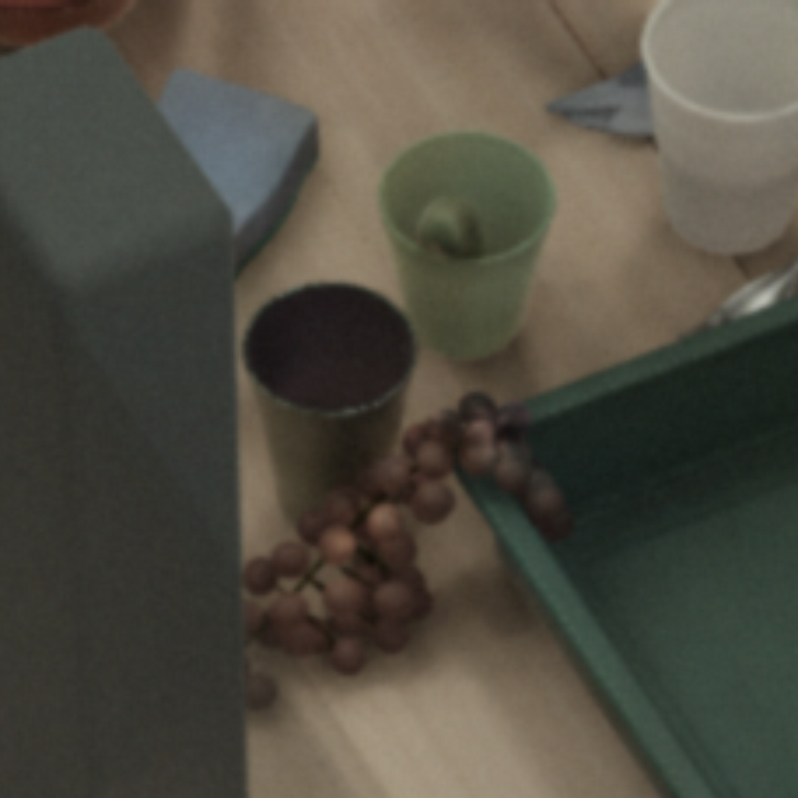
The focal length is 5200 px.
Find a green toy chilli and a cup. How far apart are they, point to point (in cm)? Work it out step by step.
Green toy chilli: at (463, 232), depth ≈ 226.4 cm
Cup: at (309, 334), depth ≈ 227.3 cm
Offset in the image plane ≈ 8.0 cm
Depth offset = 227.3 - 226.4 = 0.9 cm
Straight-line distance = √(offset in the image plane² + depth offset²) = √(8.0² + 0.9²) = 8.1 cm
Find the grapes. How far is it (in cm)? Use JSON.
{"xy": [502, 439], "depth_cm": 222.9}
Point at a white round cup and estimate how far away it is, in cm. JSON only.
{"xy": [712, 57], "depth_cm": 240.0}
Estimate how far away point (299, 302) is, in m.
2.258
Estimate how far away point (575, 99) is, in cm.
245.9
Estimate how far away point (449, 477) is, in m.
2.324
